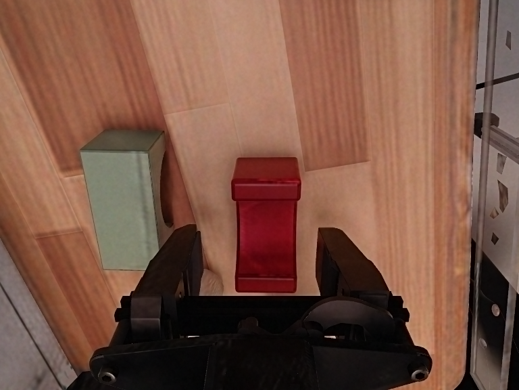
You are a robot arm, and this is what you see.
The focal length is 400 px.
Moving straight along its axis, the tool tip reaches the level of the spot at column 438, row 367 after 0.028 m.
The left/right displacement of the spot at column 438, row 367 relative to the tool tip is 0.112 m right.
To be aimed dead at the spot at column 438, row 367, I should move in my camera view down.
Measured against the claw, the spot at column 460, row 147 lies right.
Distance from the fingertips to the red block seen at column 257, row 216: 0.020 m.
The horizontal and vertical correction to target the spot at column 15, row 38 is 0.104 m left and 0.084 m up.
The gripper's vertical error to the spot at column 460, row 147, expressed in its own frame, is 0.037 m up.
